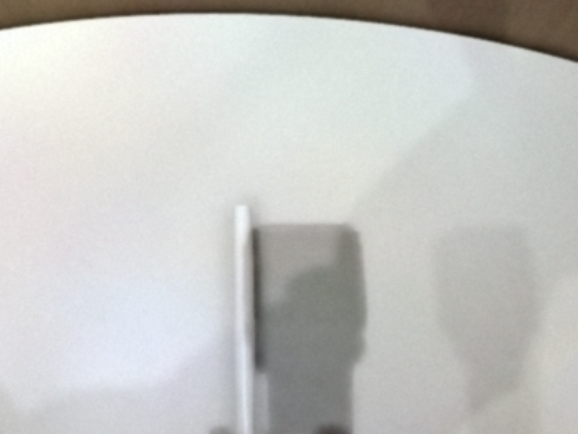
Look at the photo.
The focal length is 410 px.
the white straw at (241,211) depth value - 160 mm
straight-line distance the white straw at (241,211) to pixel (265,264) - 23 mm
pixel (135,337) camera distance - 145 mm
depth at pixel (304,187) - 177 mm
pixel (13,347) / pixel (426,107) distance - 228 mm
pixel (539,167) depth from viewpoint - 201 mm
spatial distance pixel (539,167) to pixel (478,422) - 139 mm
sensor-to-pixel (426,107) distance - 204 mm
